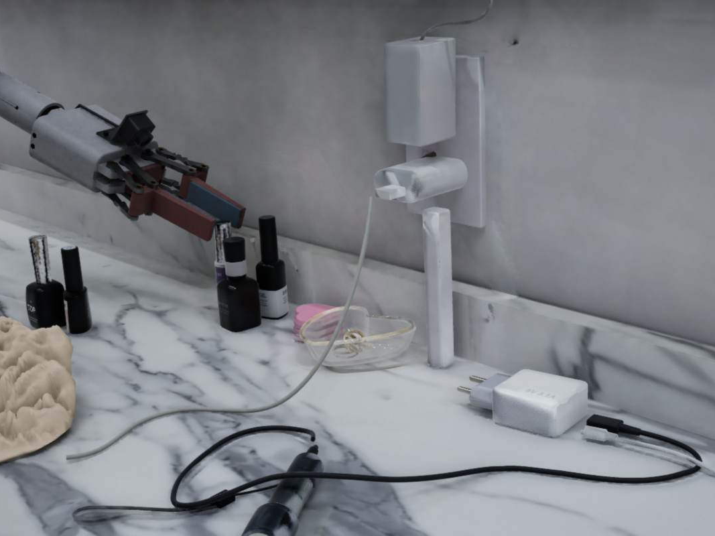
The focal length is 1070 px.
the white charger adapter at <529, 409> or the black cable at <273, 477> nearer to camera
black cable
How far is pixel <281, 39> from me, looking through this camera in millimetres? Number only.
943
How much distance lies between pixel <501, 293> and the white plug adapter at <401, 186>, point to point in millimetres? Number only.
119
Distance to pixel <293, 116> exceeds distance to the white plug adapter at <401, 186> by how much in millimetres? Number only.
170
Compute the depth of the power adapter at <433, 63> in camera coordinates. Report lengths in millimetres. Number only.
773
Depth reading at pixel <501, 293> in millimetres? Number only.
826
